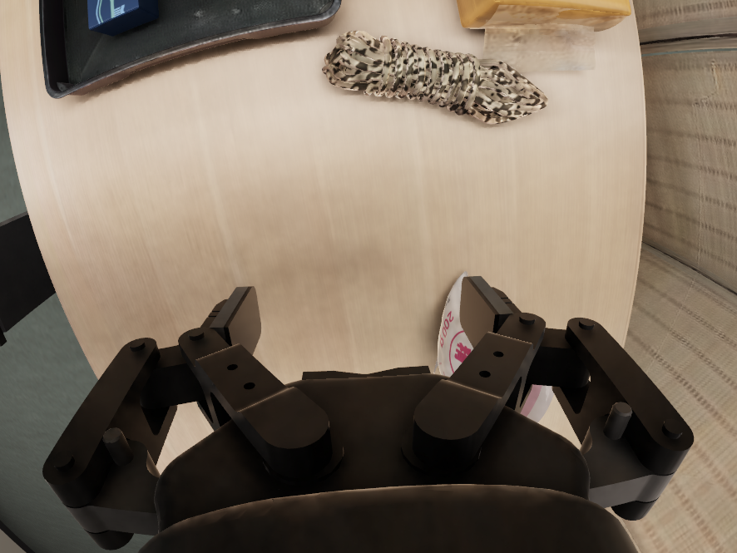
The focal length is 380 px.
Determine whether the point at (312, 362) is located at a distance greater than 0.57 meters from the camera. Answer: no
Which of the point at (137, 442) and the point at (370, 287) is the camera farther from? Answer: the point at (370, 287)
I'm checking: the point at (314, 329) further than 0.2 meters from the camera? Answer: yes
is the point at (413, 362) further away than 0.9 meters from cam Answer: no
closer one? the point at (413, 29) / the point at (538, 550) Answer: the point at (538, 550)
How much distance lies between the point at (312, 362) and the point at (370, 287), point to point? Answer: 0.107 meters
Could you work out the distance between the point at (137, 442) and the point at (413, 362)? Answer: 0.351 meters
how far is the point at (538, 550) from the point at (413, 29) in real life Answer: 0.344 meters
